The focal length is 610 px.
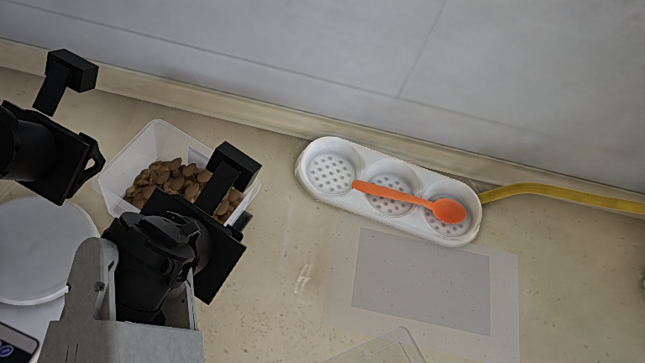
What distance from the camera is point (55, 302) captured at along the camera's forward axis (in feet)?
2.315

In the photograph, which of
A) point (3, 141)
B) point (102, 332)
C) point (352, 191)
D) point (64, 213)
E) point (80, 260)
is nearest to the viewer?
point (102, 332)

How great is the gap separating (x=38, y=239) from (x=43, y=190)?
0.157 meters

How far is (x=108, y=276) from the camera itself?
16.18 inches

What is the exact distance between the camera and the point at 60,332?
1.348 ft

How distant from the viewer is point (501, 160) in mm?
918

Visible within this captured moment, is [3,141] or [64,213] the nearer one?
[3,141]

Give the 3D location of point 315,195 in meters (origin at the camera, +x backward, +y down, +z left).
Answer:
(-0.873, 0.020, 0.010)

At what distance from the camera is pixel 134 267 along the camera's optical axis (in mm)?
426

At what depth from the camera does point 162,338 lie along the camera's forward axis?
1.382 feet

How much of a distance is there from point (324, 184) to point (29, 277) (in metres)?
0.400

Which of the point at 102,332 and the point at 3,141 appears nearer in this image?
the point at 102,332

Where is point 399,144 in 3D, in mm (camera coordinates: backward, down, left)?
(-919, -55, -115)

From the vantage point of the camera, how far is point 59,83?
1.902 feet

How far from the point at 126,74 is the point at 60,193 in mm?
325

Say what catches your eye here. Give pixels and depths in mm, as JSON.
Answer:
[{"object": "flat grey rectangular sheet", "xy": [418, 269], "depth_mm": 838}, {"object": "yellow hose", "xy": [545, 190], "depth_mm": 861}, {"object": "orange spoon", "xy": [457, 211], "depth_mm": 902}]

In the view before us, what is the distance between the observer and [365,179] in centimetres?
90.4

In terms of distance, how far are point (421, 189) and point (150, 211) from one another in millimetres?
447
